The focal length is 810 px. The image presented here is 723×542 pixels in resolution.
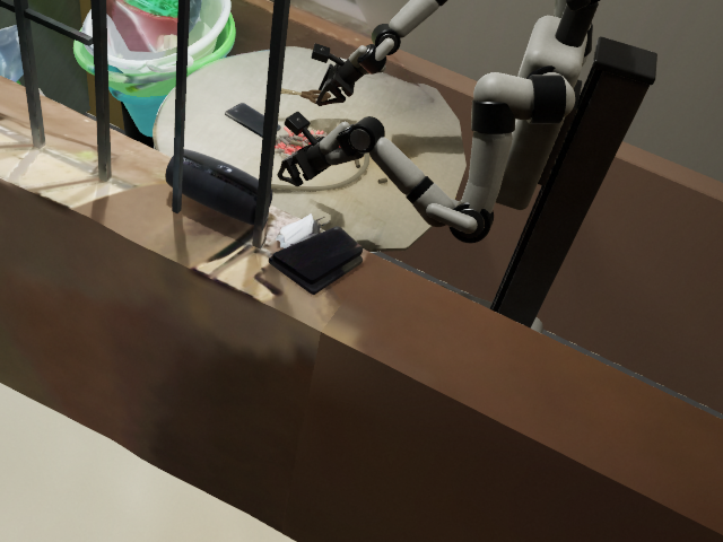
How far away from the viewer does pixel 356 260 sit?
1.635 metres

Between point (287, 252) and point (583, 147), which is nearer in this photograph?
point (287, 252)

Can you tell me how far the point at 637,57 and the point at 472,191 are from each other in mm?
443

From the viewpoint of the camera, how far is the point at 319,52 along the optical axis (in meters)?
1.993

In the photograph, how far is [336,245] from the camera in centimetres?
163.5

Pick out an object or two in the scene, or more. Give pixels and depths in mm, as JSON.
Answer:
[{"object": "long grey tube", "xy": [289, 186], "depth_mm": 1956}, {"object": "black rectangular box", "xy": [327, 260], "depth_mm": 1603}, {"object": "black smartphone", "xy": [251, 117], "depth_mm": 2124}]

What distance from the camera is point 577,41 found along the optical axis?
164.4cm

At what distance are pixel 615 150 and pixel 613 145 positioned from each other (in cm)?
1.5

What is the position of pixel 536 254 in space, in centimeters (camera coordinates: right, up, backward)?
(43.8, 4.1, -202.2)

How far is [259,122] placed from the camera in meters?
2.116

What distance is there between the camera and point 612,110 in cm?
169.5

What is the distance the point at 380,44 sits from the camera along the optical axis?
195.5 centimetres

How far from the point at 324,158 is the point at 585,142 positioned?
1.881 feet

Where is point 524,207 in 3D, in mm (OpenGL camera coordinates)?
(384, 150, -1896)

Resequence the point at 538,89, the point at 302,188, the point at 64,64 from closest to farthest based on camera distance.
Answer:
the point at 538,89, the point at 302,188, the point at 64,64

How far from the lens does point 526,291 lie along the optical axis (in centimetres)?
211.6

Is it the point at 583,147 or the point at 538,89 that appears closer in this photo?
the point at 538,89
